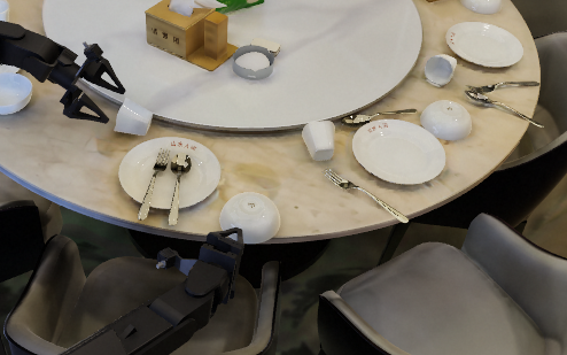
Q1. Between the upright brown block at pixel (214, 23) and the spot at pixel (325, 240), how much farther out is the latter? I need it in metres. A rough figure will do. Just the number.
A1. 0.7

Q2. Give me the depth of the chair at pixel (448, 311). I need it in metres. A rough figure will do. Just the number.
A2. 1.6

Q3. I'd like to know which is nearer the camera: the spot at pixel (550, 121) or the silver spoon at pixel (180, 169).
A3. silver spoon at pixel (180, 169)

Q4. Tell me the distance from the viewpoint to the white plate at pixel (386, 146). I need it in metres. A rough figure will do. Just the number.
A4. 1.5

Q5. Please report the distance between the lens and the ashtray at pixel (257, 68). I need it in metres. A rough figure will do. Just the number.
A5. 1.6

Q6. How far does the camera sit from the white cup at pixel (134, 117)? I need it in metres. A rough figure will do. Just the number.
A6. 1.4

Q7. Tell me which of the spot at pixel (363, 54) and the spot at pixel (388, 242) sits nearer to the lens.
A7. spot at pixel (363, 54)

